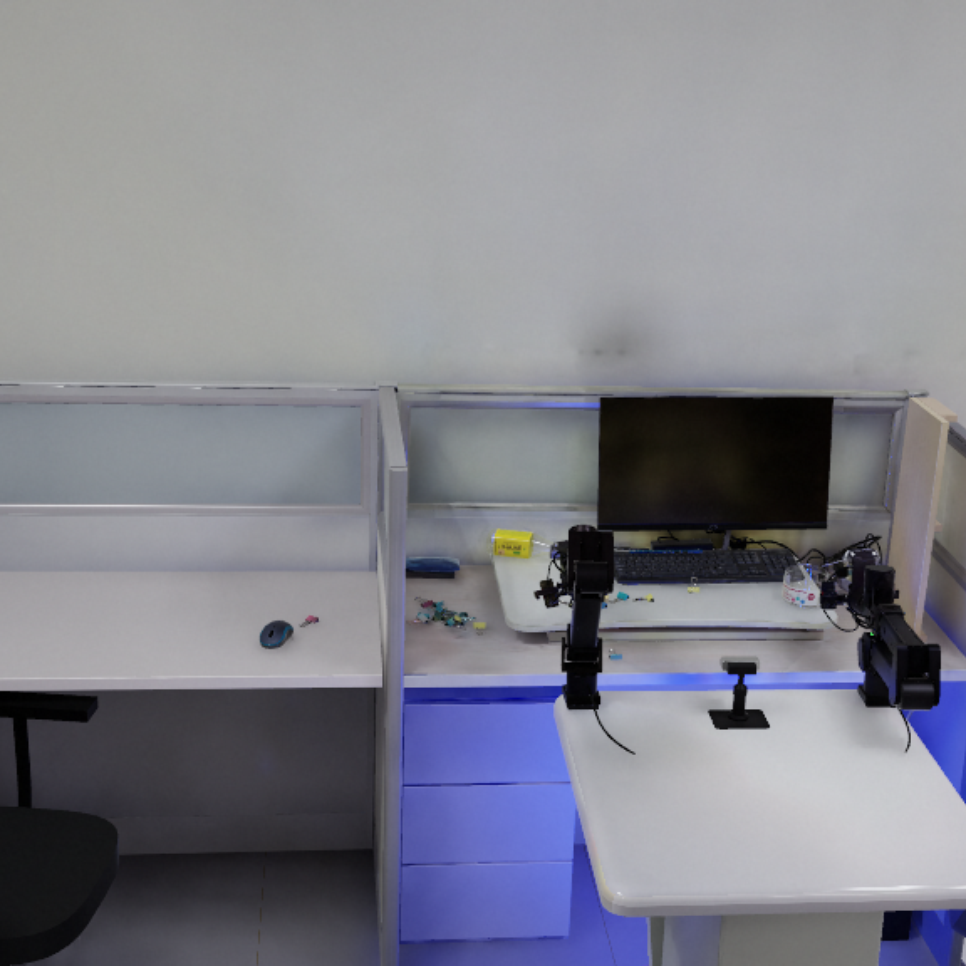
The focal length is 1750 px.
the black monitor at (x=705, y=441) span across: 0.32 meters.
the black monitor at (x=705, y=441) max extent: 0.54 meters.
